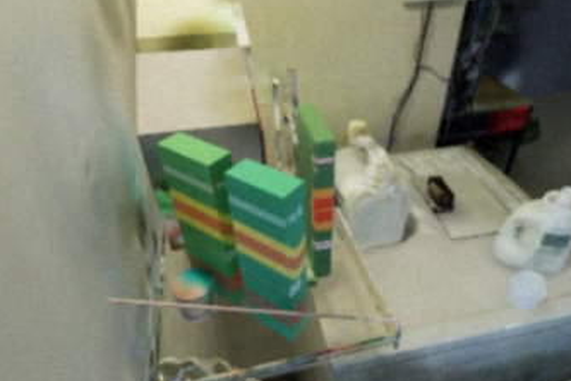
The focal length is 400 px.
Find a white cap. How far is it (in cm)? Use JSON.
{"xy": [525, 280], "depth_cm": 86.2}
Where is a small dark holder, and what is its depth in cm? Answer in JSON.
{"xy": [432, 198], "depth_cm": 109.7}
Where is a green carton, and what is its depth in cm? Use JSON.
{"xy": [270, 194], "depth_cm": 34.9}
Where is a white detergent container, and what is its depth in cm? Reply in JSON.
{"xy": [559, 211], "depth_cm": 82.1}
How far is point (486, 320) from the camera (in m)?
0.817
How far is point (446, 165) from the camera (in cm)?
127.5
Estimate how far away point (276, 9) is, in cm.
107.1
